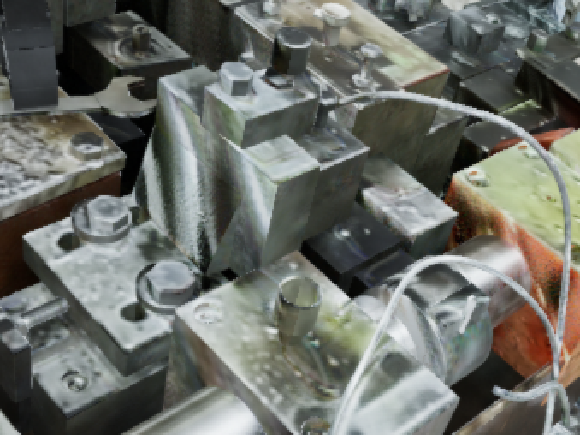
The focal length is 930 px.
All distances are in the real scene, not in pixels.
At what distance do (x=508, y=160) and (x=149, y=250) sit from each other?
282mm

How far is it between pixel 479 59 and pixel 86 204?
0.477 metres

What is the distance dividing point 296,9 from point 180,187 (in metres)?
0.210

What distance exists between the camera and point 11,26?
21.19 inches

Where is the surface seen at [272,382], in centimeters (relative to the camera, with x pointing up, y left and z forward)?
(-8.9, 0.9, 49.4)

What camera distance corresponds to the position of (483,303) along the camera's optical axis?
0.560 m

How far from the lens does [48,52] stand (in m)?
0.556

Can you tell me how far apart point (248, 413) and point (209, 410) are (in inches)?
0.83

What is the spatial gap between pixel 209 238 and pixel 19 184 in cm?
12.1

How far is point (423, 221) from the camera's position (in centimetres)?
63.5

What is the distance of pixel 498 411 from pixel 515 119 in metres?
0.335

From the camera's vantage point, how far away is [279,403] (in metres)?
0.484

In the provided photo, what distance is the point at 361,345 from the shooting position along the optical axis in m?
0.524

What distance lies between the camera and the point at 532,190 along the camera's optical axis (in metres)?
0.666

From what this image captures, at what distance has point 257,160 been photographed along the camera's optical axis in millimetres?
525

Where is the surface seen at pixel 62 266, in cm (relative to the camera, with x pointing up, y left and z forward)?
(-2.9, 13.5, 55.7)

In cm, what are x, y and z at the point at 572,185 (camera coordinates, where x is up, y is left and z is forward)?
(2.4, -21.0, 67.9)

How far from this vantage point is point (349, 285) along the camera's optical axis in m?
0.600
